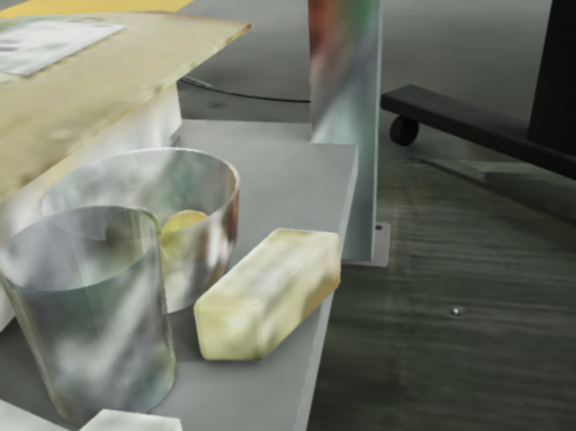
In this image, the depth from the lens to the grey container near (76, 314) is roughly 0.280 metres.
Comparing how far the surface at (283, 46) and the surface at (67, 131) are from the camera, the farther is the surface at (283, 46).
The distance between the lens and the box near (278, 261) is 0.371 metres.
